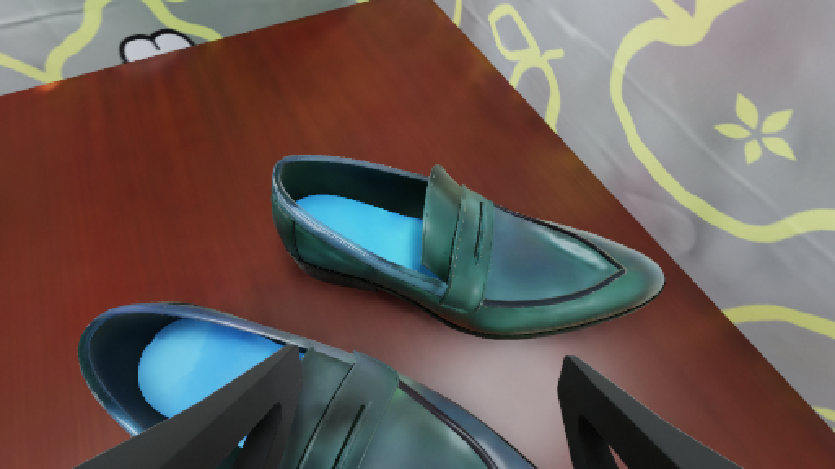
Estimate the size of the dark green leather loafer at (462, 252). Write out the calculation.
Actual size ≈ 27.3 cm
Edge pixels: (272, 183), (629, 313)
Size in pixels = √((629 − 272)² + (313 − 183)²) = 380 px
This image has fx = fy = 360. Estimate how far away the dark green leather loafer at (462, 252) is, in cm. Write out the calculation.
Distance = focal length × actual size ÷ size in pixels = 360 × 27.3 ÷ 380 = 25.9 cm
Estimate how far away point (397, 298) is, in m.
0.312
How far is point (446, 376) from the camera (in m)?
0.283
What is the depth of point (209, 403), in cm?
7.0
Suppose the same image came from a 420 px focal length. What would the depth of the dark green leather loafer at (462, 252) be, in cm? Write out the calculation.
Distance = focal length × actual size ÷ size in pixels = 420 × 27.3 ÷ 380 = 30.2 cm
